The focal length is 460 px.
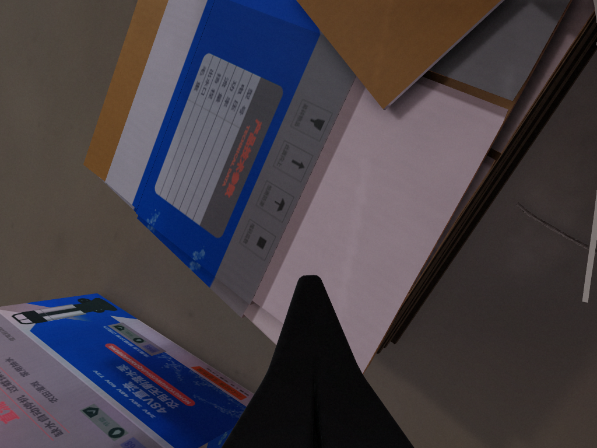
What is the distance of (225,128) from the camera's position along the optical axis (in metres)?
0.421

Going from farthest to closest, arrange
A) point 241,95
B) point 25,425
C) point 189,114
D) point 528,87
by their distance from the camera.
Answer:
point 25,425, point 189,114, point 241,95, point 528,87

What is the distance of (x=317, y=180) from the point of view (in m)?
0.371

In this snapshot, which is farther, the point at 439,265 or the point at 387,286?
the point at 439,265

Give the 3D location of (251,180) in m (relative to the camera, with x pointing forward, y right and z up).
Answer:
(0.405, -0.041, 0.038)

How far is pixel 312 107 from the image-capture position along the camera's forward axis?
374 mm

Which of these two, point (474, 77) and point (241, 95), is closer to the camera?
point (474, 77)

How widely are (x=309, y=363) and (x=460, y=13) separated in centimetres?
29.7

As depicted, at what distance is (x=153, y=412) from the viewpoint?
0.544 m

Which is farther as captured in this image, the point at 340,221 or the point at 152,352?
the point at 152,352

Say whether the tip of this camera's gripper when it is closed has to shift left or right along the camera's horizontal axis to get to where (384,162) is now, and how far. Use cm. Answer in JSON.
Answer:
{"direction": "right", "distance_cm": 6.1}

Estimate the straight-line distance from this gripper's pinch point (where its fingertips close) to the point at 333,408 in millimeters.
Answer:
45

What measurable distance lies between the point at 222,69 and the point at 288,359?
0.390 m

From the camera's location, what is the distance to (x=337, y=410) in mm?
68

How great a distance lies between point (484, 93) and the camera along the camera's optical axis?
0.309 meters

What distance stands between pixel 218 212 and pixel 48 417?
0.305 meters

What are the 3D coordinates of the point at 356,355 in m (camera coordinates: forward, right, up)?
(0.354, 0.045, -0.101)

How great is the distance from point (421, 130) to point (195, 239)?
0.756ft

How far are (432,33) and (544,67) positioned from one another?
7.5 cm

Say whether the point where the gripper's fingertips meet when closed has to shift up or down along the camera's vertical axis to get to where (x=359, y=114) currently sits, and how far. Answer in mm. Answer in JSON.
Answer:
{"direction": "up", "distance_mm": 100}

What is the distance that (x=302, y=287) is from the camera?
0.328 ft

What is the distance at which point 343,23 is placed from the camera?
348 mm

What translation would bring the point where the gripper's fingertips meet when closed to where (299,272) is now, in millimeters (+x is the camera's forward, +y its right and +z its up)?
(267, -2, -24)

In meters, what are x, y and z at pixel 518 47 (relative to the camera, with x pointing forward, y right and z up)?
(0.297, 0.142, 0.114)

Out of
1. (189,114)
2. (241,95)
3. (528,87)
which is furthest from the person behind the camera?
(189,114)

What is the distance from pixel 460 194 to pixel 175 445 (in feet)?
1.321

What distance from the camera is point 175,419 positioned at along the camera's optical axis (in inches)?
21.40
